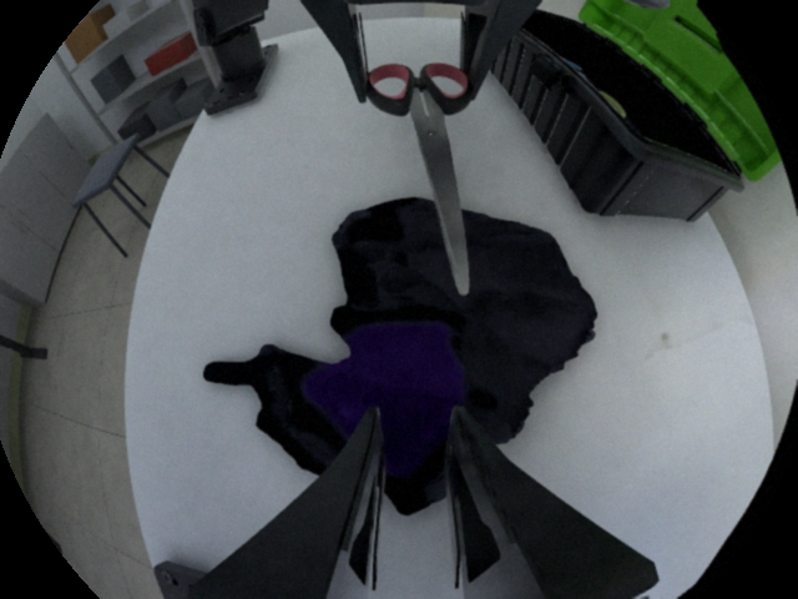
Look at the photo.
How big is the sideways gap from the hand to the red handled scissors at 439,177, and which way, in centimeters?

Looks like 1.1cm to the right.

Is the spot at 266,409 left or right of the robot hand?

Left, no doubt.

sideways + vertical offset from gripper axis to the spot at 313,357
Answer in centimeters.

Shift 5.1cm to the left and 1.2cm down.

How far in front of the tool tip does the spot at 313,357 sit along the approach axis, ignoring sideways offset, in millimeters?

Looks like 53mm.

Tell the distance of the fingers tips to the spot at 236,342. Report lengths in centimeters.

11.7cm, roughly.

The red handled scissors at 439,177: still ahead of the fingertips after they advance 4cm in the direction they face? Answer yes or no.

yes

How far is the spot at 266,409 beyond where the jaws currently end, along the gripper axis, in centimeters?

2.5cm.

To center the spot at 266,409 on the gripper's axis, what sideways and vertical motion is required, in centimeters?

Move 7.2cm to the left and 2.6cm down.

